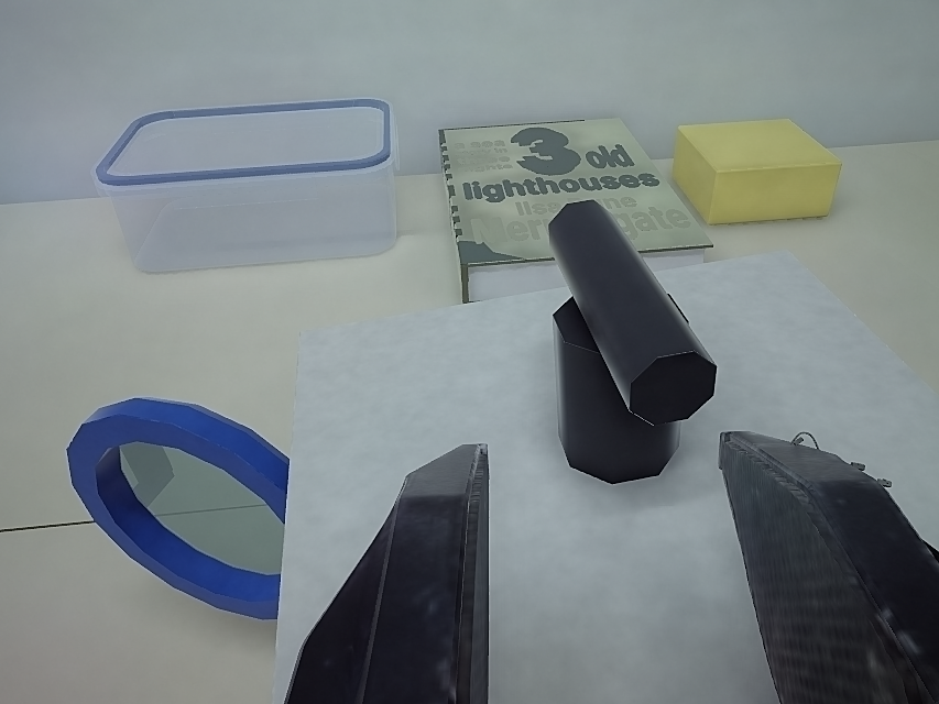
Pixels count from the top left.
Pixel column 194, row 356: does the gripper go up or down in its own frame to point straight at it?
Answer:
In the gripper's frame, pointing straight at pixel column 194, row 356 requires the gripper to move down.
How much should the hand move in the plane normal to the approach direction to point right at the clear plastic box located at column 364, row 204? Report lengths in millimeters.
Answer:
To center the clear plastic box located at column 364, row 204 on the tool axis, the gripper moves 115 millimeters left and 81 millimeters down.
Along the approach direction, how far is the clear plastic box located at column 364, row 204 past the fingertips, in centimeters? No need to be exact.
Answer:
Projected onto the approach axis, the distance from the fingertips to the clear plastic box located at column 364, row 204 comes to 43 centimeters.
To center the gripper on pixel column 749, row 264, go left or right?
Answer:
To grasp pixel column 749, row 264, the jaws have to slide right.
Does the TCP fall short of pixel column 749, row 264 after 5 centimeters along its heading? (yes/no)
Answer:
Yes
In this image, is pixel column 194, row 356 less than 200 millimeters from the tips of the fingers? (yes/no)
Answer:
No
